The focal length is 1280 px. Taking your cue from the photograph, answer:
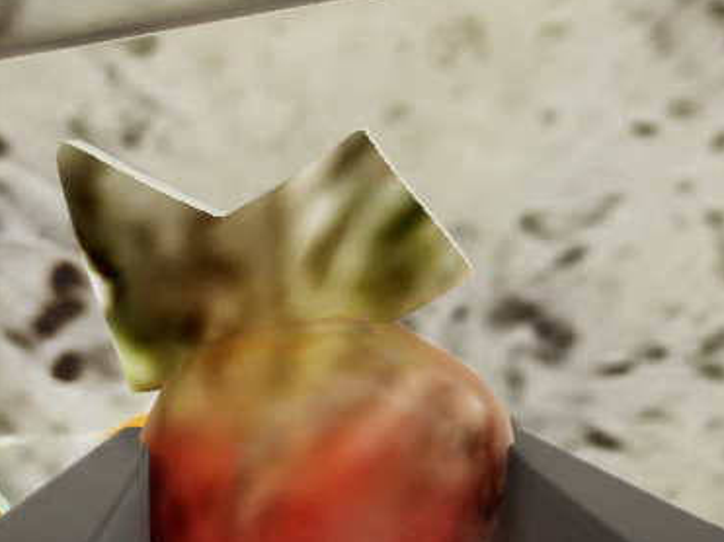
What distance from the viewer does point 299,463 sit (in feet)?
0.29

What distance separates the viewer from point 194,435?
0.302 ft

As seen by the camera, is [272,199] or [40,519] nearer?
[40,519]

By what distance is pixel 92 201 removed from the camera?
9.6 centimetres

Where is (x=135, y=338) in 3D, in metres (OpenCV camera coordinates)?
(-0.017, 0.005, 0.097)

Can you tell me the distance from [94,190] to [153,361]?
0.045 ft

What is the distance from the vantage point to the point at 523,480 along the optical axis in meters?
0.09

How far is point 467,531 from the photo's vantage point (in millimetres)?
98

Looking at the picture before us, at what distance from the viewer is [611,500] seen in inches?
3.22

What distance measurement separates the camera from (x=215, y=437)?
0.09m

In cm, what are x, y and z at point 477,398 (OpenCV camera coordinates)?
(0.8, 0.9, 9.5)

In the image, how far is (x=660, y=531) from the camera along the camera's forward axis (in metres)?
0.07
